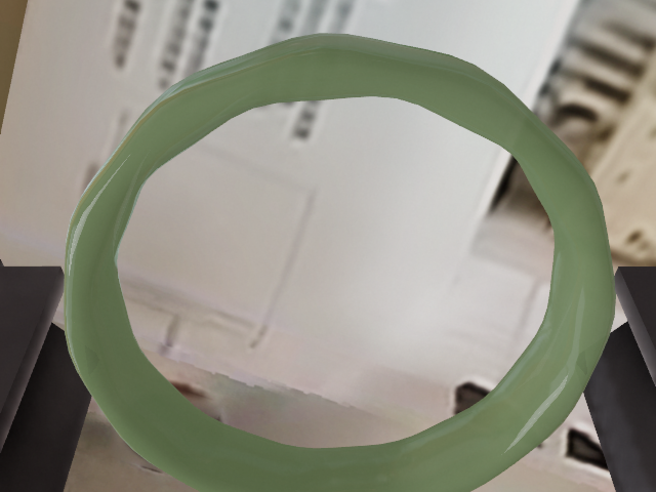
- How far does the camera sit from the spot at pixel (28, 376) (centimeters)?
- 7 cm
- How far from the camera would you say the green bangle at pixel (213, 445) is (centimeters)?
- 10 cm
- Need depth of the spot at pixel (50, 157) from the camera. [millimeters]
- 105 mm
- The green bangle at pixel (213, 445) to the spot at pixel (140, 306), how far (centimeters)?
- 3 cm
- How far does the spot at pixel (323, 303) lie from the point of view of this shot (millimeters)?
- 111 mm
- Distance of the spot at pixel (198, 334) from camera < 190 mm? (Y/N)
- Y
